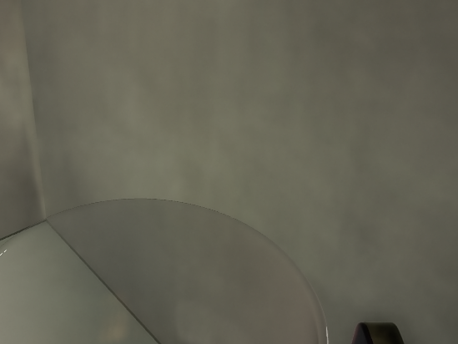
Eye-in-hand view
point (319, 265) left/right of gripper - right
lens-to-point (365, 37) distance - 0.13 meters
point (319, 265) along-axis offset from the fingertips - 0.02 meters
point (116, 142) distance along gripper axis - 0.09 meters
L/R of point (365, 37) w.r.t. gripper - right
